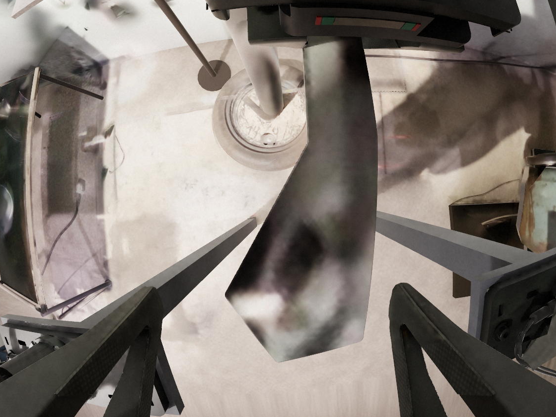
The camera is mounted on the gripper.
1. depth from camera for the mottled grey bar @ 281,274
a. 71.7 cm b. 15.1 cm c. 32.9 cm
b. 15.1 cm
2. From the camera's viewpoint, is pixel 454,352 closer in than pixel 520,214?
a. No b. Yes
b. Yes
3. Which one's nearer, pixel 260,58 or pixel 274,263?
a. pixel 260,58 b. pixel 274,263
b. pixel 274,263
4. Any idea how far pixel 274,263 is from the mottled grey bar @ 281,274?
0.7 cm
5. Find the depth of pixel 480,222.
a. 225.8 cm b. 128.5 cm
b. 128.5 cm
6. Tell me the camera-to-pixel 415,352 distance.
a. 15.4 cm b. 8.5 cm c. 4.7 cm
b. 8.5 cm
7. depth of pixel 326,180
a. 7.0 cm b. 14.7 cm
b. 14.7 cm
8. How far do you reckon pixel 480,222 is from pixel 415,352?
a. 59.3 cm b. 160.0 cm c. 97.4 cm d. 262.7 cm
b. 160.0 cm
